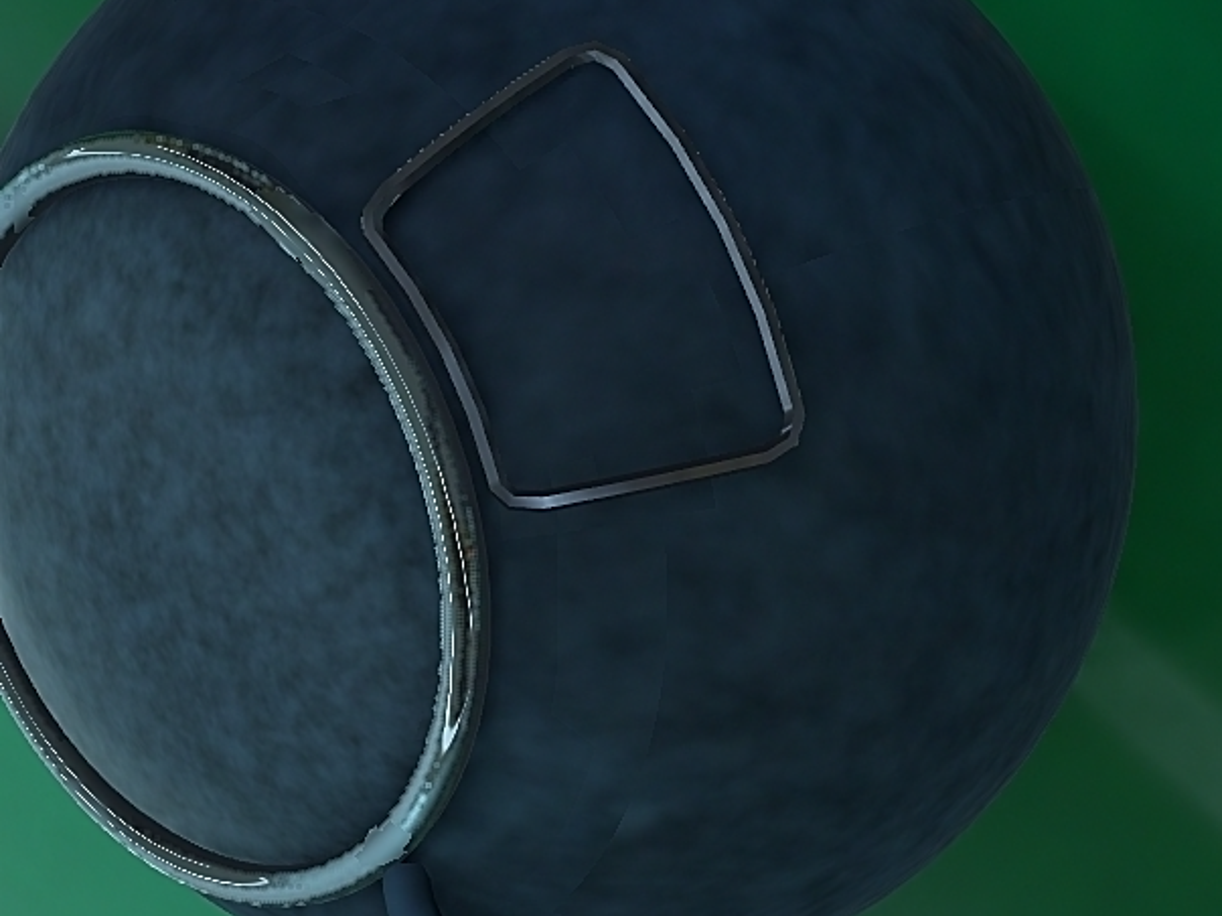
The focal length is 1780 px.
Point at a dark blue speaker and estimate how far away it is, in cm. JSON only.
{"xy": [538, 596], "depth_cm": 14.4}
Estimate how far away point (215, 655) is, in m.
0.157
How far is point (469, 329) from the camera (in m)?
0.142
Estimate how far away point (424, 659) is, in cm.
14.8
